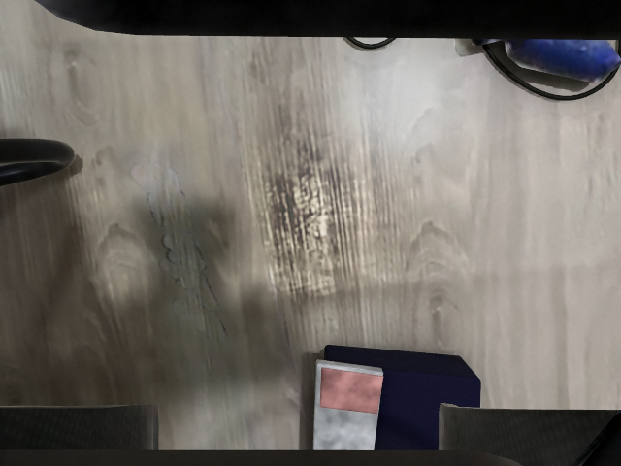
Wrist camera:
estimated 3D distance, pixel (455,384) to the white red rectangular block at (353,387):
80 millimeters
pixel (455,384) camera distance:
346 millimeters
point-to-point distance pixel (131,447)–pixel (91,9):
83 millimeters
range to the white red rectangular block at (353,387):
335 millimeters
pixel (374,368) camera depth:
339 millimeters
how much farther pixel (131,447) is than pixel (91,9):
64 millimeters
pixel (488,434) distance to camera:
69 millimeters
